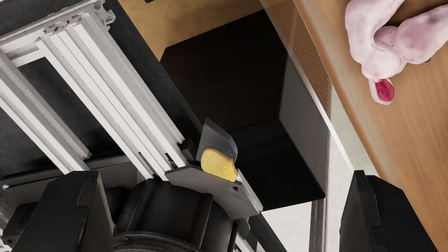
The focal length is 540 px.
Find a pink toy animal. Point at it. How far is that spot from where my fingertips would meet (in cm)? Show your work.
Where the fingertips would meet: at (227, 203), depth ≈ 12.0 cm
Pink toy animal: at (370, 47), depth ≈ 28.6 cm
Ahead = object depth − fingertip depth = 28.6 − 12.0 = 16.6 cm
Right of the fingertips ≈ 7.7 cm
Down from the fingertips ≈ -6.0 cm
Straight-line distance = √(ahead² + right² + down²) = √(16.6² + 7.7² + (-6.0)²) = 19.3 cm
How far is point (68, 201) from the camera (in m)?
0.105
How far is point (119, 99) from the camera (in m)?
0.371
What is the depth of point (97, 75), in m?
0.358
